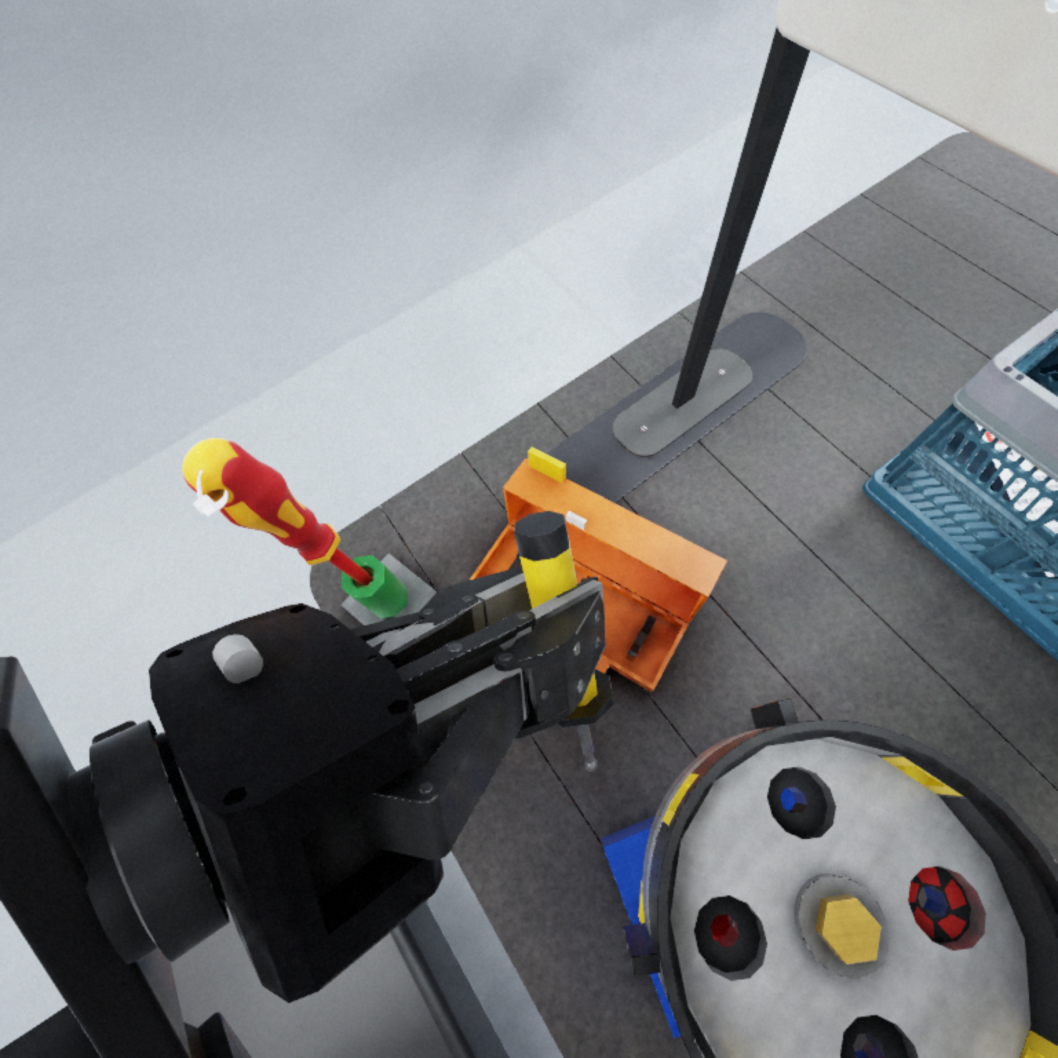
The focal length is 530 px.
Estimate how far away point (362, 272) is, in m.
1.554
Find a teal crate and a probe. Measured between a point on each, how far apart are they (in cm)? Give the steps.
Teal crate: pixel (1006, 540), depth ≈ 34.7 cm
Probe: pixel (550, 536), depth ≈ 18.0 cm
Difference across the image ≈ 30.3 cm
Depth difference = 34.7 − 18.0 = 16.7 cm
Distance = √(difference across the image² + depth difference²) = √(30.3² + 16.7²) = 34.6 cm
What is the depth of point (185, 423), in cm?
138.6
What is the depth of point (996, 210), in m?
0.532
